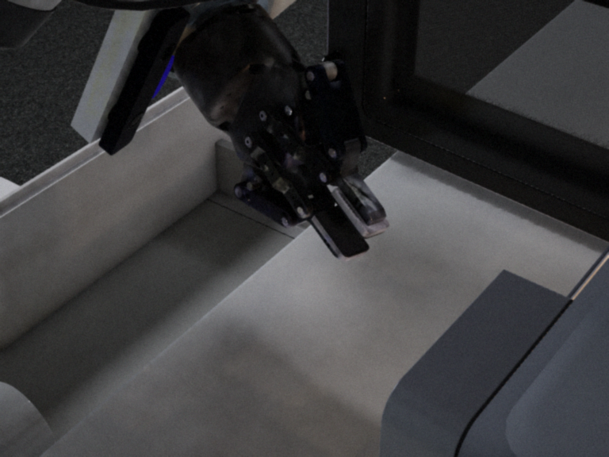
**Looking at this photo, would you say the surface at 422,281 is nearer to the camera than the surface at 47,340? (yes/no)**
yes

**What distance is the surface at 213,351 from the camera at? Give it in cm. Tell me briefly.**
Estimated at 69.6 cm.

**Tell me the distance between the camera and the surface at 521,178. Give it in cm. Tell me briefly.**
Estimated at 79.1 cm.

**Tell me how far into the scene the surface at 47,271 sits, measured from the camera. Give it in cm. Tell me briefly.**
Maybe 98.9 cm.

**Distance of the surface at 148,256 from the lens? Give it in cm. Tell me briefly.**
About 108.7 cm.

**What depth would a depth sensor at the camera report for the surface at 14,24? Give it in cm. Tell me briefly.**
Roughly 63.0 cm from the viewpoint.

